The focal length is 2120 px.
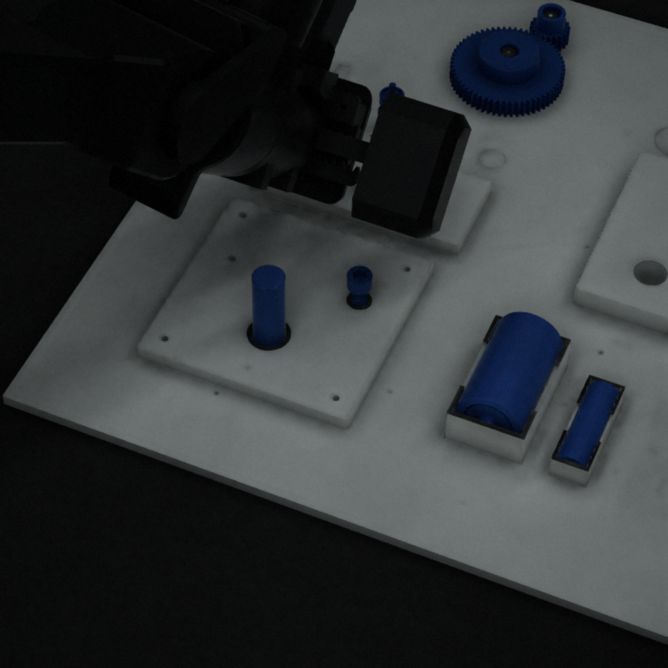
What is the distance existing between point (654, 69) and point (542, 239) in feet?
0.48

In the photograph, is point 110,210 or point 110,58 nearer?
point 110,58

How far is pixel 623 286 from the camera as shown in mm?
1049

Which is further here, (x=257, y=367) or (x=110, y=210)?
(x=110, y=210)

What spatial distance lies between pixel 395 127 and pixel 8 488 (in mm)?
247

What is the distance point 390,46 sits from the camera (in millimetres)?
1180

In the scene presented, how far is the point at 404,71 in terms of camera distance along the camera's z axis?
3.829ft

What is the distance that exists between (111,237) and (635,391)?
0.908 feet

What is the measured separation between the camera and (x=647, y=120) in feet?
3.76

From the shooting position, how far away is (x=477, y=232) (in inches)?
42.90

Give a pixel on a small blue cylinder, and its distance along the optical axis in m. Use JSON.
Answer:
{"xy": [359, 274], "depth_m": 1.038}

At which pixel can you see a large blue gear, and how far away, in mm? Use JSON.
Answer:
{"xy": [470, 67], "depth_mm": 1156}

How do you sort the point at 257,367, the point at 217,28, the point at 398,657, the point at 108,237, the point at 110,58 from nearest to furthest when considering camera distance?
the point at 110,58 < the point at 217,28 < the point at 398,657 < the point at 257,367 < the point at 108,237

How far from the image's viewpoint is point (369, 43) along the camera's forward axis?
1.18 meters

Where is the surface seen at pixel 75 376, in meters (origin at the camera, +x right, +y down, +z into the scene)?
(-0.125, 0.020, 1.024)

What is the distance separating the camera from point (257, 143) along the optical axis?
3.035 feet

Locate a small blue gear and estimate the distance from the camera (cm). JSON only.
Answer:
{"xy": [558, 30], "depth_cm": 117.2}

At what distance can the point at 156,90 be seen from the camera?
819mm

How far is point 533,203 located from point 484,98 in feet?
0.24

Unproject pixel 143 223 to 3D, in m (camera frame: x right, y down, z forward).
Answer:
(-0.098, -0.057, 1.090)
